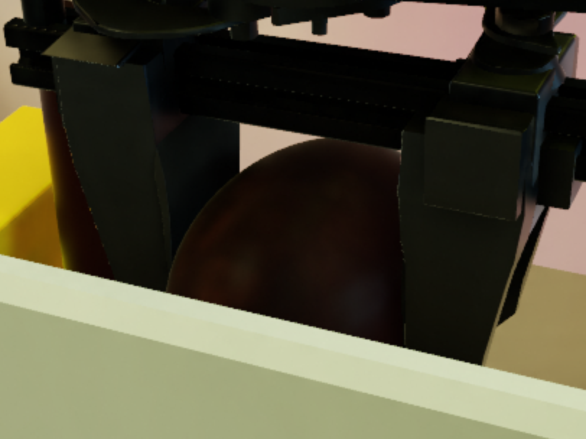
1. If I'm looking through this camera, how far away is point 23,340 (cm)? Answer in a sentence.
It's 15.1 centimeters away.
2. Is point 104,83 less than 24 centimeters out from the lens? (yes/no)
yes
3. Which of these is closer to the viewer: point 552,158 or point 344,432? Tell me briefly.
point 344,432
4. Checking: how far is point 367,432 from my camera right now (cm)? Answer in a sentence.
Its depth is about 13.6 centimeters.
